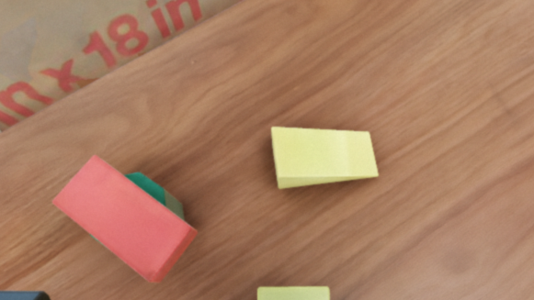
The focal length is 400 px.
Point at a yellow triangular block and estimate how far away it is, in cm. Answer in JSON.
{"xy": [299, 165], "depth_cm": 21.7}
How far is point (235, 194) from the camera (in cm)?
23.6
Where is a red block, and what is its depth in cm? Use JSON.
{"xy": [155, 231], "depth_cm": 17.5}
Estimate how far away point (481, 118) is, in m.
0.247
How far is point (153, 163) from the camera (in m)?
0.243
